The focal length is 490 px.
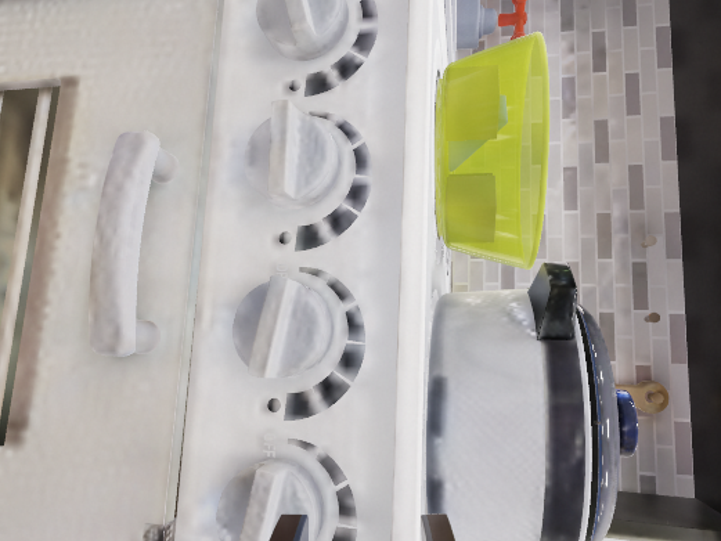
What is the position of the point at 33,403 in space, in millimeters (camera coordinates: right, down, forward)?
(-150, 62, 230)

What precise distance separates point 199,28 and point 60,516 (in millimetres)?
236

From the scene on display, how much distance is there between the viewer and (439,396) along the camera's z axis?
192mm

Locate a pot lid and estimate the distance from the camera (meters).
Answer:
[605,426], 0.179 meters

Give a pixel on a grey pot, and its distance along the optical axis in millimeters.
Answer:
(494, 367), 191 millimeters

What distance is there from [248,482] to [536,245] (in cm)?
16.0

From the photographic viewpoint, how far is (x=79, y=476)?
218 mm

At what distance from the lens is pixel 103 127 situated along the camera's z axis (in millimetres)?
251

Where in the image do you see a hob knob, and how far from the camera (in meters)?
(263, 336), 0.186 meters

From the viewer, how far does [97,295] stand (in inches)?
7.90

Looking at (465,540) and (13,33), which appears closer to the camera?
(465,540)

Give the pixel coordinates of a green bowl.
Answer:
(472, 94)

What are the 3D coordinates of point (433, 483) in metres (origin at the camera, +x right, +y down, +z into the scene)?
(0.029, 0.084, 0.190)

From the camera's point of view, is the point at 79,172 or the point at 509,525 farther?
the point at 79,172

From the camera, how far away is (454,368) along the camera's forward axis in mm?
195

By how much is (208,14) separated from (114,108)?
66 mm

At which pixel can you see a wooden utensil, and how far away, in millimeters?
[635,395], 405 millimeters

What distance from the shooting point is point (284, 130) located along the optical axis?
19.8 centimetres

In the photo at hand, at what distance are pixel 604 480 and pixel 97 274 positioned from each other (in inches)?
8.32

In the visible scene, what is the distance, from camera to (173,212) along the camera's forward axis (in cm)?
23.3

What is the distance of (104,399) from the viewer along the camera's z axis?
8.78 inches

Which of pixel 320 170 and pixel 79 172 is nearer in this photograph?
pixel 320 170
